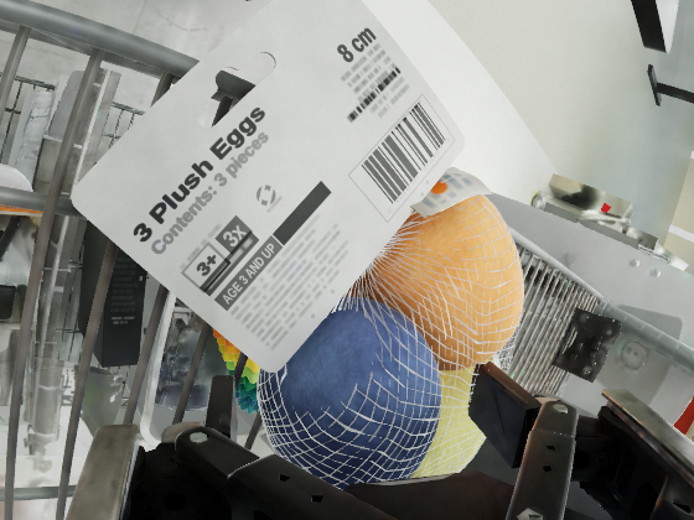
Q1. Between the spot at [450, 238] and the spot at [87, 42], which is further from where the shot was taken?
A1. the spot at [450, 238]

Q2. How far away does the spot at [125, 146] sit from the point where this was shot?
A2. 0.104 m

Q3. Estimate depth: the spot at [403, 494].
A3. 0.091 m

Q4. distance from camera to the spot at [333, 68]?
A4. 0.130 m

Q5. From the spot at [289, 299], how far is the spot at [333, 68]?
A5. 0.067 m

